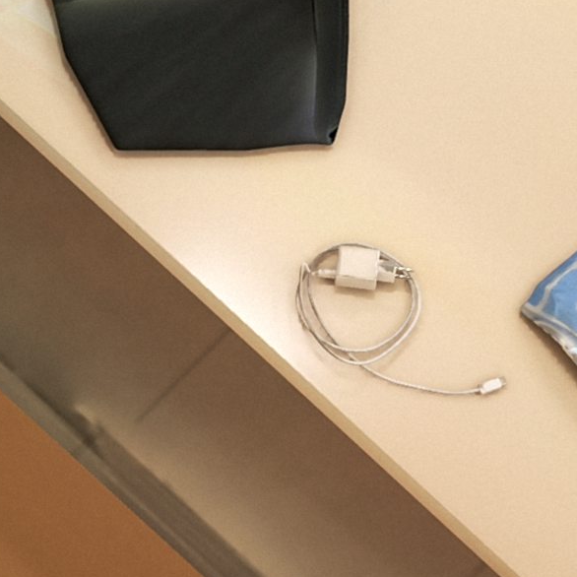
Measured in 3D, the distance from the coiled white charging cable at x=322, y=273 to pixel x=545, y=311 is 22 cm.
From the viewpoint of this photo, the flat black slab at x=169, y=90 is 197 cm away.
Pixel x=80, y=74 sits 196 cm from the camera.
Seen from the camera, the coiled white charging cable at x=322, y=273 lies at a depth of 191 cm.
